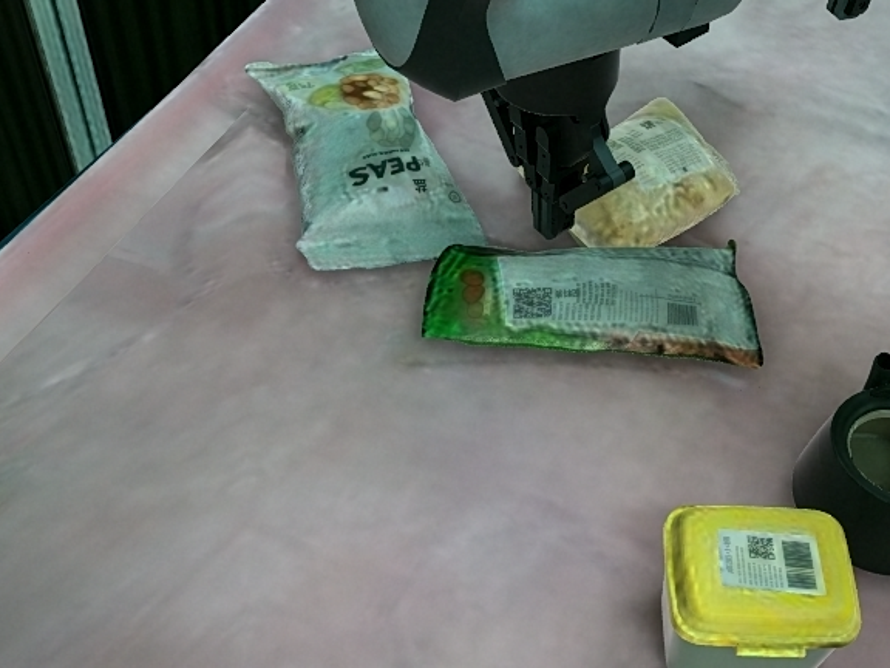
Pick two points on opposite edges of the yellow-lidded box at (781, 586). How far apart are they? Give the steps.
True size ≈ 9.0 cm
Opposite edges: (663, 586), (855, 586)
Apparent size = 855 - 663 = 192 px
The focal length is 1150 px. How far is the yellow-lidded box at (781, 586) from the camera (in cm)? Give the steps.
Distance from the camera = focal length × true size / apparent size = 1150 × 9.0 / 192 = 53.9 cm
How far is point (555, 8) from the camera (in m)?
0.46
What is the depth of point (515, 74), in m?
0.49
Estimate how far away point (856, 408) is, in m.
0.64
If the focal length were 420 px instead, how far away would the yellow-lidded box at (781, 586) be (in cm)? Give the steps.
Distance from the camera = focal length × true size / apparent size = 420 × 9.0 / 192 = 19.7 cm
